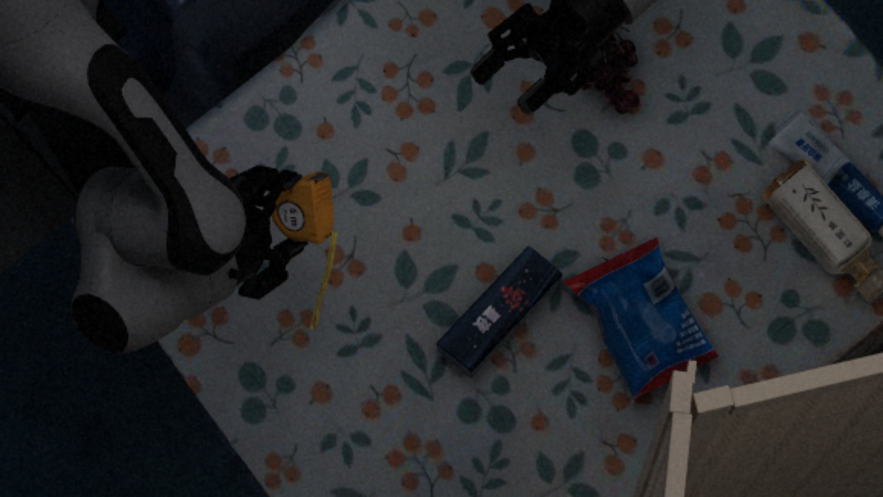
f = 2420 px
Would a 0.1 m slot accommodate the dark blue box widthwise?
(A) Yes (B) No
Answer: A
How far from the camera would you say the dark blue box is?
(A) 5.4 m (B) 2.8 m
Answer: B
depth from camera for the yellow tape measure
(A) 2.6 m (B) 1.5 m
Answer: A
